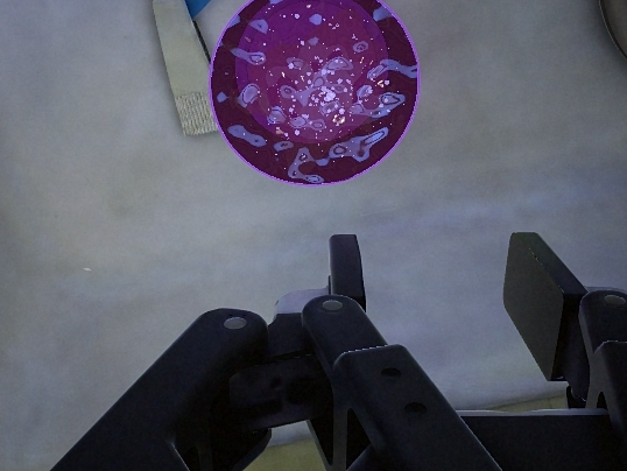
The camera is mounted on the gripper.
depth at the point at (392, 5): 402 mm
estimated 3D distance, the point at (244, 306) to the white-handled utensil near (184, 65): 160 mm
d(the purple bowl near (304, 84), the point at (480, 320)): 174 mm
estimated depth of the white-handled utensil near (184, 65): 402 mm
